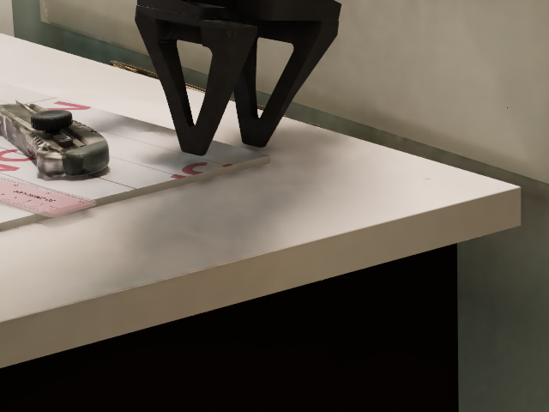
1. what is distance of the pink plastic ruler at x=46, y=201 to the camera
(Unit: millimeters) Leave out the unit.
957
2. If I'm looking through this camera, how far away is point x=320, y=273 (millimeters)? Leave out the unit.
910
3. Point x=452, y=384 is less than 2000 millimetres from camera, true?
yes
4. Not the pixel distance, the real one: how far is point x=389, y=155 from point x=452, y=384 (millimeters)? Leave out the unit.
127
